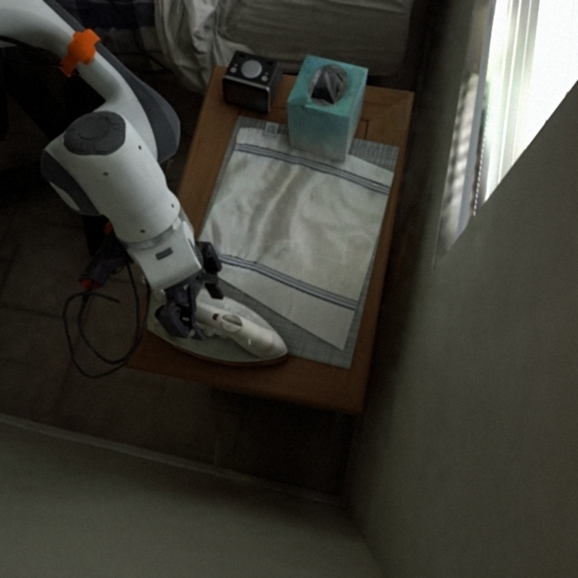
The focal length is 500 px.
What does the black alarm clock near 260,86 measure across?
I'd put it at 4.4 in.

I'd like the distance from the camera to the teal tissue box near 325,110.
About 33.2 in.

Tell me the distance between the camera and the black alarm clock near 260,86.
It's 37.3 in away.

